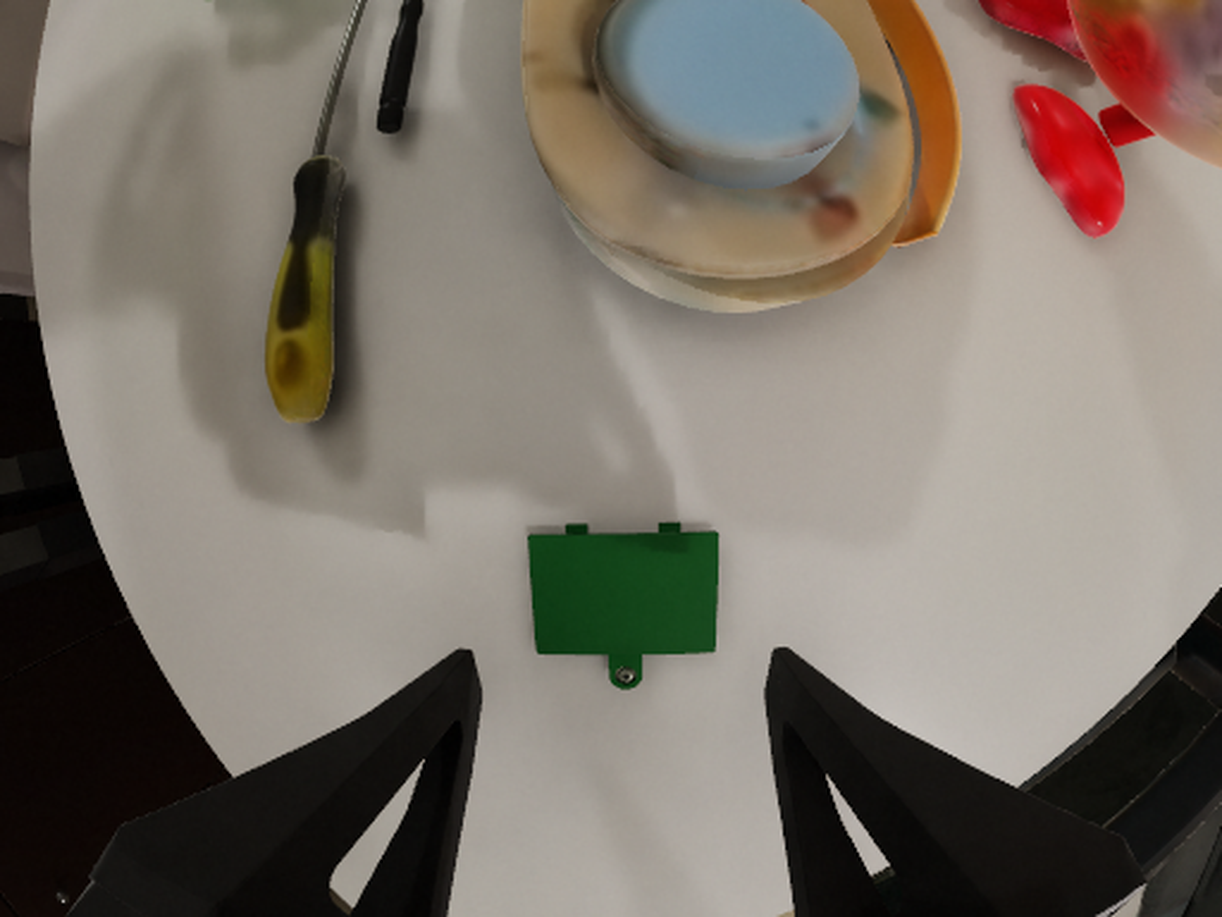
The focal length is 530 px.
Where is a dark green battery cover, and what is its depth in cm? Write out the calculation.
Location: (614, 619)
Edge pixels: (532, 607), (718, 603)
Size in pixels = √((718 - 532)² + (607 - 603)²) = 186 px
Actual size ≈ 4.6 cm
Distance = focal length × actual size / size in pixels = 530 × 4.6 / 186 = 13.1 cm
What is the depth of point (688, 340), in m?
0.122
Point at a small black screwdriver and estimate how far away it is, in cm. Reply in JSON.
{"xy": [402, 56], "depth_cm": 10.8}
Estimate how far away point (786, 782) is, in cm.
8.0
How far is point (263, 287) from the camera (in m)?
0.125
